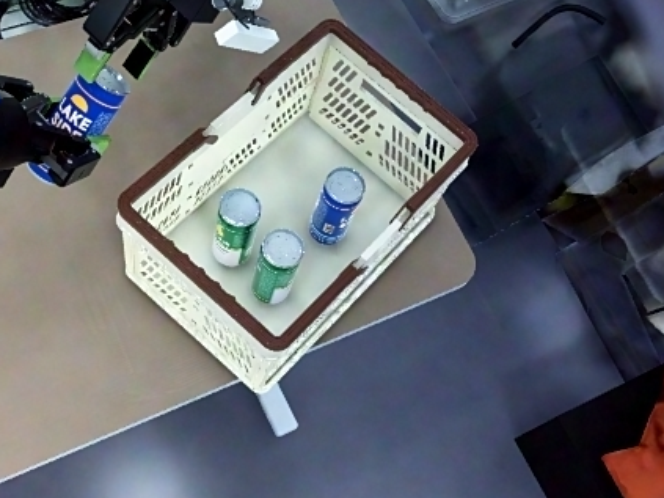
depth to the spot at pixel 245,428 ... 1.95 m
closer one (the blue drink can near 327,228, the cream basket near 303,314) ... The cream basket
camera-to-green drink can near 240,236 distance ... 1.05 m
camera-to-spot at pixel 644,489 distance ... 1.72 m
